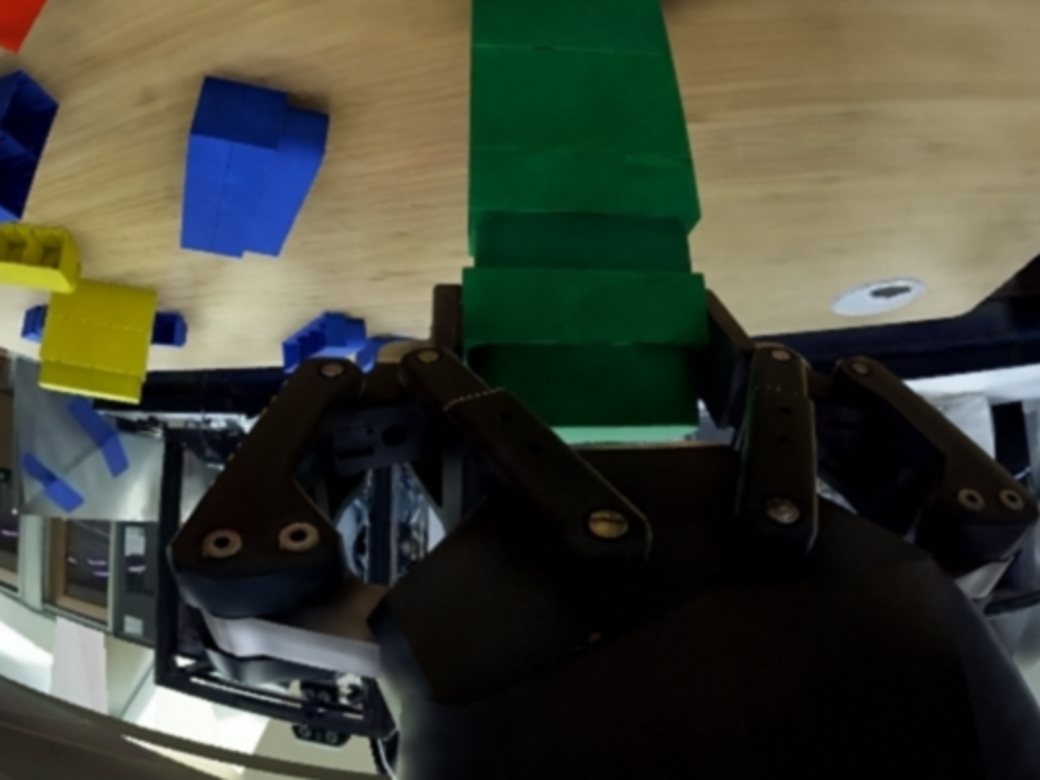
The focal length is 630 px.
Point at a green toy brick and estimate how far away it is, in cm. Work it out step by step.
Pixel: (568, 210)
Endpoints: (468, 207), (701, 213)
Size in pixels = sqrt((701 - 468)^2 + (213 - 207)^2) = 233 px
Real size ≈ 6.3 cm
Depth = focal length * real size / size in pixels = 630 * 6.3 / 233 = 17.0 cm
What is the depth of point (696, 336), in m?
0.15
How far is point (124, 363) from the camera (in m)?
0.48
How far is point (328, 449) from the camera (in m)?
0.12
